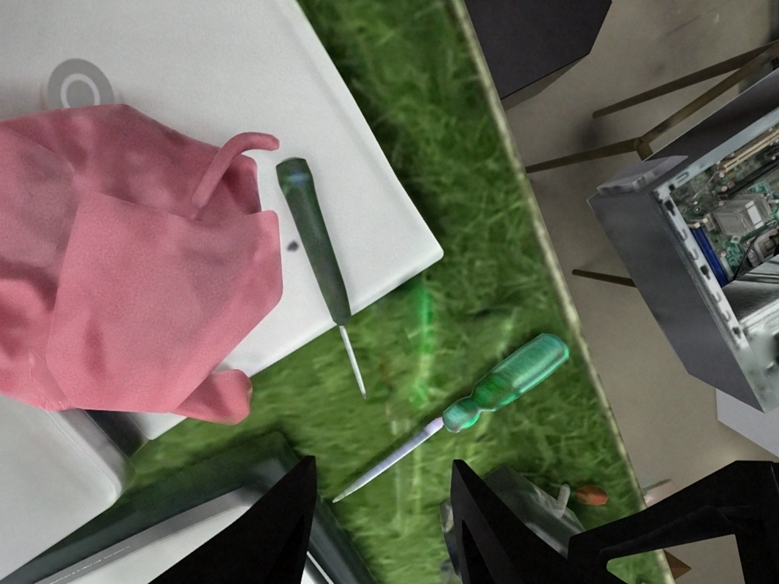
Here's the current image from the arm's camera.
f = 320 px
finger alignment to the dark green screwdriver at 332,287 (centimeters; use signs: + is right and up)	(-3, 4)
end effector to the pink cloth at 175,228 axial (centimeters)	5
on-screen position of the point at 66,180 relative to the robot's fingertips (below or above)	above
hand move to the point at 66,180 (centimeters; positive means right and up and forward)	(-13, 9, 6)
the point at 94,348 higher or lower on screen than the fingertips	higher
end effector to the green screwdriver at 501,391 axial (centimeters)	8
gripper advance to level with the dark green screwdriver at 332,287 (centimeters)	8
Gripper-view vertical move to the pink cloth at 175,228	up
